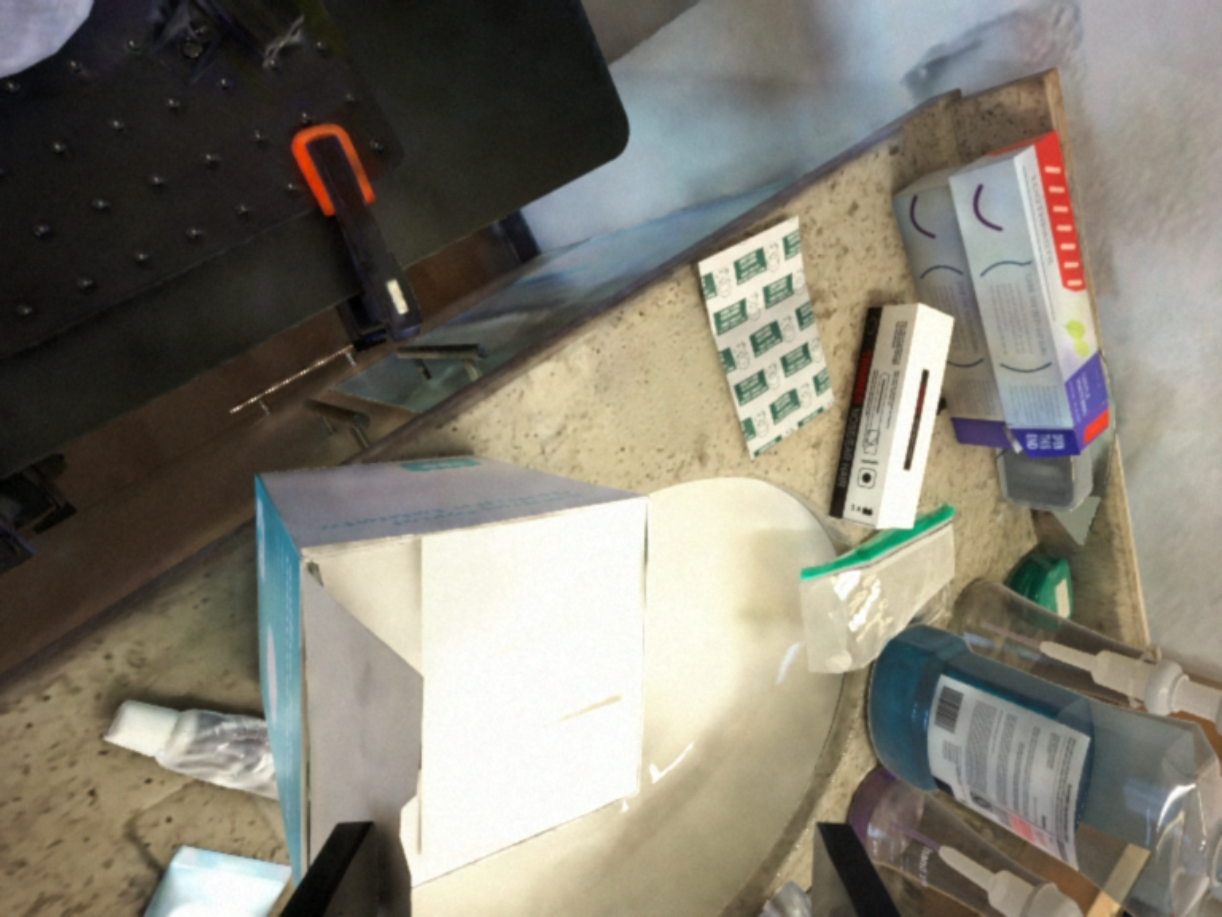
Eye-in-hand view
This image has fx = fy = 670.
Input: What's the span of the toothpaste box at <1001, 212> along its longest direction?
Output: 22.4 centimeters.
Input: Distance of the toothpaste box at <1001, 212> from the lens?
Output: 43.0 centimeters.
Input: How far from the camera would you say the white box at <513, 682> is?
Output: 19.4 centimeters.
